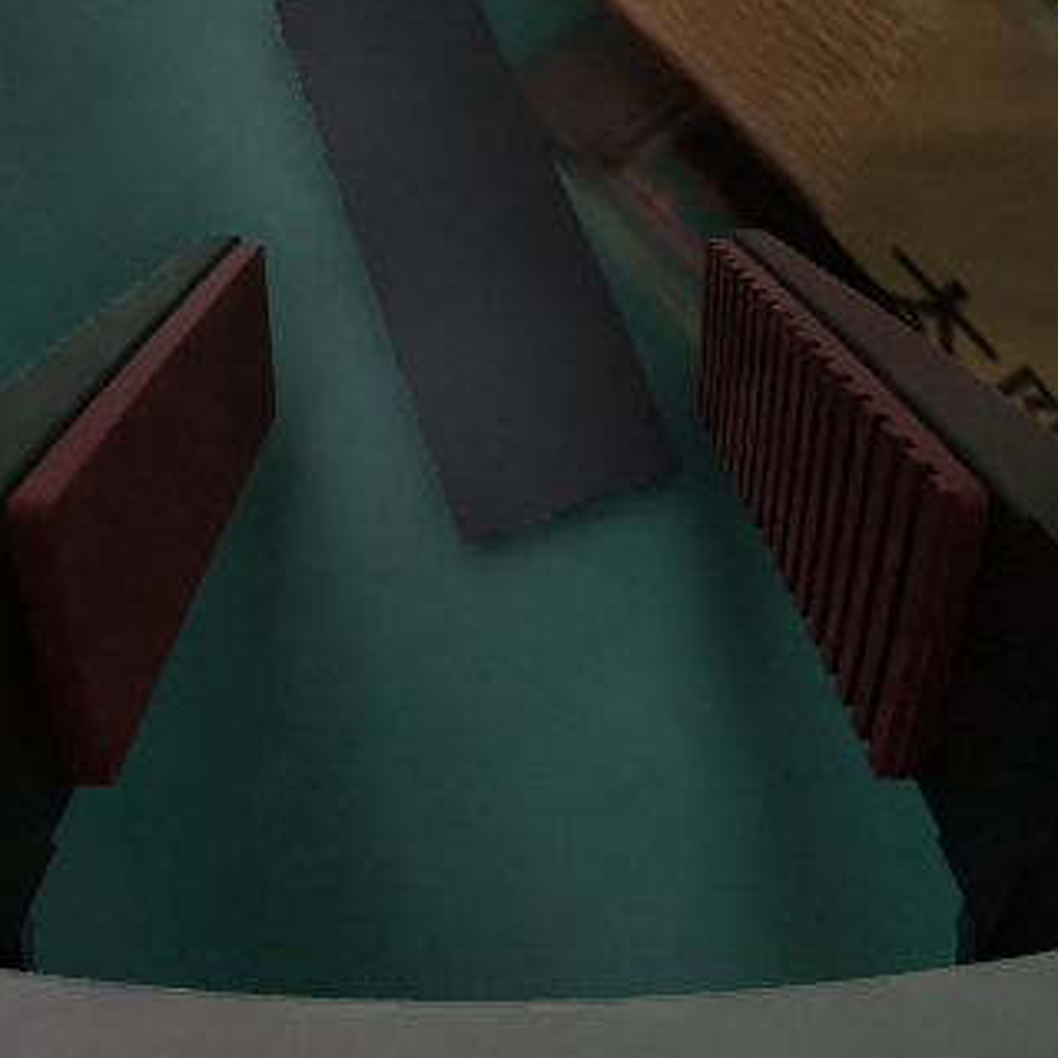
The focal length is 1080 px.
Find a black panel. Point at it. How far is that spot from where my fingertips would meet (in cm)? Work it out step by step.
Where the fingertips would meet: at (485, 323), depth ~ 12.5 cm
Black panel: at (492, 396), depth ~ 14.3 cm
Forward = object depth - fingertip depth = 14.3 - 12.5 = 1.8 cm
Right of the fingertips ~ 0.2 cm
Down from the fingertips ~ 0.7 cm
Distance = sqrt(forward**2 + right**2 + down**2) = sqrt(1.8**2 + 0.2**2 + 0.7**2) = 1.9 cm
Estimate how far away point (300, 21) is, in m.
0.160
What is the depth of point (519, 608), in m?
0.140
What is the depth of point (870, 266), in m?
0.125
